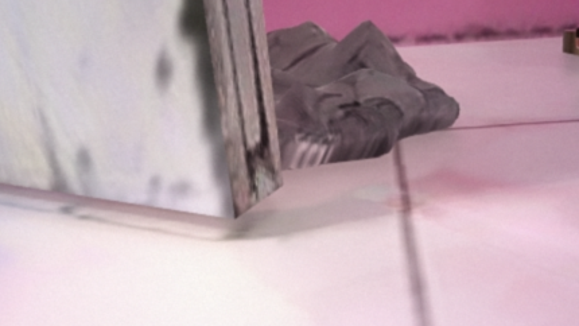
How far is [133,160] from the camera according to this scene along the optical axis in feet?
0.746

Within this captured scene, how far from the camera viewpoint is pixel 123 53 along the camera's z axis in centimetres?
21.2

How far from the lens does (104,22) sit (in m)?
0.212

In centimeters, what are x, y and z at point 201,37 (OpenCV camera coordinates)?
(-2.7, -4.0, 19.2)

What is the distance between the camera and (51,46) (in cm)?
22.9

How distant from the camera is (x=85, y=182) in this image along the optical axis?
0.246m

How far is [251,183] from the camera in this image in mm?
217

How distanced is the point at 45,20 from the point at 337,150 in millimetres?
127

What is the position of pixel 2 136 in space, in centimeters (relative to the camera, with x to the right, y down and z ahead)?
(-11.9, -1.1, 26.4)

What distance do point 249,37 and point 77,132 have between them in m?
0.080

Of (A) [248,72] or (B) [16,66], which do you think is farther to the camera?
(B) [16,66]

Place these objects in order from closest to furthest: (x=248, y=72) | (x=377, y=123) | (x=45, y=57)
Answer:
(x=248, y=72), (x=45, y=57), (x=377, y=123)

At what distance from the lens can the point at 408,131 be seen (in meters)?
0.294

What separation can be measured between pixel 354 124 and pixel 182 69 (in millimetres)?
96

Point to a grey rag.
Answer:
[364,77]

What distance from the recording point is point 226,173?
0.675ft

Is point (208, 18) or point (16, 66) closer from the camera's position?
point (208, 18)
